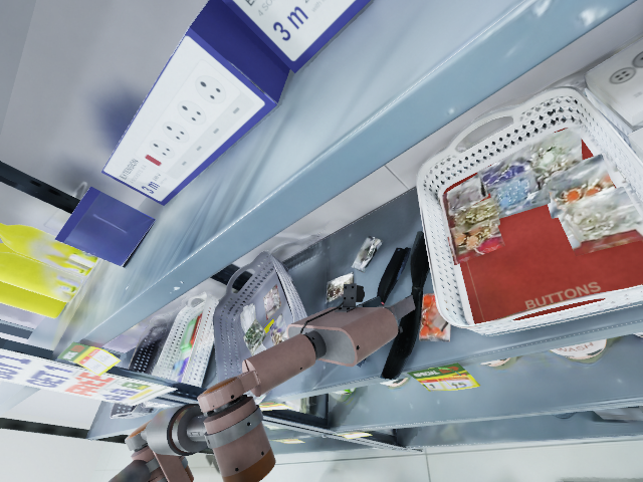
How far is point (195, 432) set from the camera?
0.38 meters

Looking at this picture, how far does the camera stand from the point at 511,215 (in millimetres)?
504

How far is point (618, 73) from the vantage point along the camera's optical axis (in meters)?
0.42

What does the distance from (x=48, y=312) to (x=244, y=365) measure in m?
0.84

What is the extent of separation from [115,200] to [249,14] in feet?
1.10

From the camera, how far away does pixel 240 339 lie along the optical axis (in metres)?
0.90

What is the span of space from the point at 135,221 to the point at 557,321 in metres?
0.59

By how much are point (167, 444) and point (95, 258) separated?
663mm

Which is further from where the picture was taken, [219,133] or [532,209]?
[532,209]

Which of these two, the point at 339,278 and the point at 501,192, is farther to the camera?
the point at 339,278

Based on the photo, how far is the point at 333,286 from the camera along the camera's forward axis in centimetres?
72.6

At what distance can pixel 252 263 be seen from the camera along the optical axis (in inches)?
36.12

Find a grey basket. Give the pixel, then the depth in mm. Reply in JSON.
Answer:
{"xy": [288, 290], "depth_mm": 771}

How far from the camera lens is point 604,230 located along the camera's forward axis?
1.319 ft

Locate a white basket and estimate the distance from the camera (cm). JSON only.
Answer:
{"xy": [628, 165], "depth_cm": 38.6}

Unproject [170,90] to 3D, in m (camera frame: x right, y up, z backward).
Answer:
(-0.152, 0.151, -0.327)

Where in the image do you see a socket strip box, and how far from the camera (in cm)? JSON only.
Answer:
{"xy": [231, 75], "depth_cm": 30.1}

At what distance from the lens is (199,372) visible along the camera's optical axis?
0.95m

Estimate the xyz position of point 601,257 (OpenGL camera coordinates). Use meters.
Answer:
(0.340, -0.020, -0.395)
